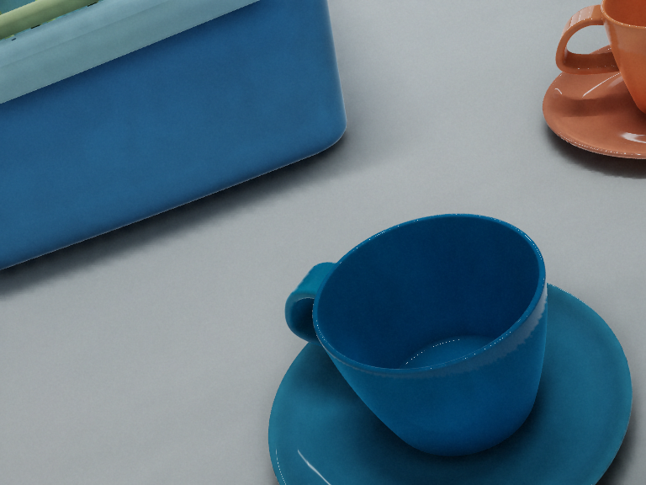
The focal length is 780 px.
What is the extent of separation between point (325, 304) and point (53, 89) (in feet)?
0.55

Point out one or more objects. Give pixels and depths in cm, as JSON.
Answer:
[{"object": "blue mug", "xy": [463, 336], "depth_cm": 22.7}]

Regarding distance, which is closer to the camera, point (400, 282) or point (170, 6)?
point (400, 282)

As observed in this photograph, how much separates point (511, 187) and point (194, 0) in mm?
137

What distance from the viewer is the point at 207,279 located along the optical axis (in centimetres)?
30.5

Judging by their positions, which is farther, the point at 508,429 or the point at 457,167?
the point at 457,167

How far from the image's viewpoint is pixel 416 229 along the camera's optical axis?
215 mm

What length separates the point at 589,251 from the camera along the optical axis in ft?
0.81

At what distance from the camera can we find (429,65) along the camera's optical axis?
397 millimetres

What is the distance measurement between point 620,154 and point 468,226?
0.09 meters

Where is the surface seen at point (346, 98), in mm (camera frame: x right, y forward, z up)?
(12, 397, 73)

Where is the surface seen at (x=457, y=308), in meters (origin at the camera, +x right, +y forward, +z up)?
(0.039, 0.224, -0.019)

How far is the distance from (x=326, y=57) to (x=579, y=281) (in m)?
0.15

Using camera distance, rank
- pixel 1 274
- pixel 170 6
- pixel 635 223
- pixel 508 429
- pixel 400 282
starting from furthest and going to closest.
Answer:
pixel 1 274, pixel 170 6, pixel 635 223, pixel 400 282, pixel 508 429

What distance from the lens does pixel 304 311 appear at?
0.23 meters

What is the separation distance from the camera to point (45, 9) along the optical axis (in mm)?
298

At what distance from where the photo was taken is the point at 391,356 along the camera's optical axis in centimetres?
22.3

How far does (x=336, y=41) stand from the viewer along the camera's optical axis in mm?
465
